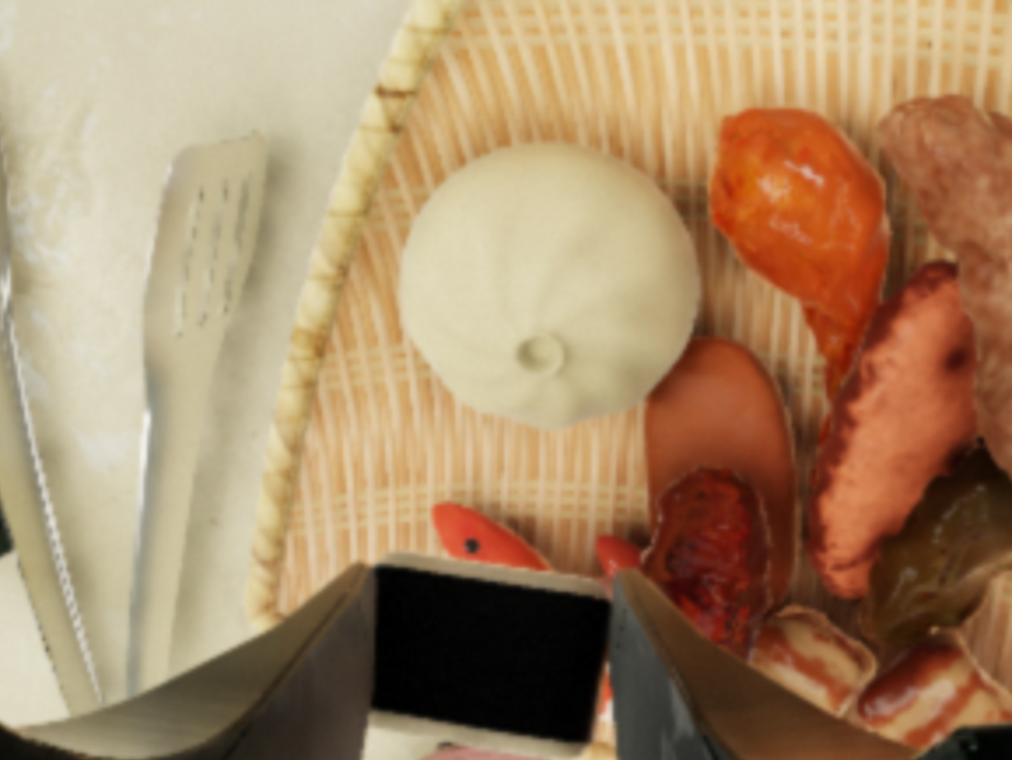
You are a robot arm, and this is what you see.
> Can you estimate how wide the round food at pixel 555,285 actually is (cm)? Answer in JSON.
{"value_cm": 5.6}
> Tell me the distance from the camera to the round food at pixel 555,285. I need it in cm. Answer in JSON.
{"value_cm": 16.6}
